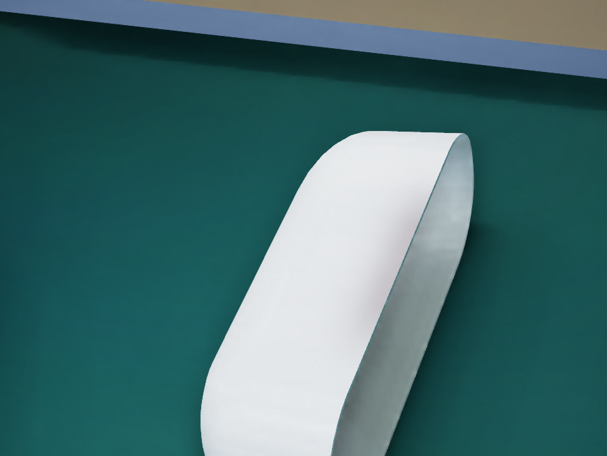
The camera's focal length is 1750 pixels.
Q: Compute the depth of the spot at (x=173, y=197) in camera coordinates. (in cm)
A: 45.6 centimeters
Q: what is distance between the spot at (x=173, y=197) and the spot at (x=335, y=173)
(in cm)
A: 6.3 centimeters
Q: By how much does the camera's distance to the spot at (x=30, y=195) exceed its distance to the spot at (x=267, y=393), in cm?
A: 10.0 centimeters
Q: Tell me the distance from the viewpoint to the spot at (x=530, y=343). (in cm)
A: 41.2 centimeters
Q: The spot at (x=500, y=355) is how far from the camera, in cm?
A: 41.0 centimeters
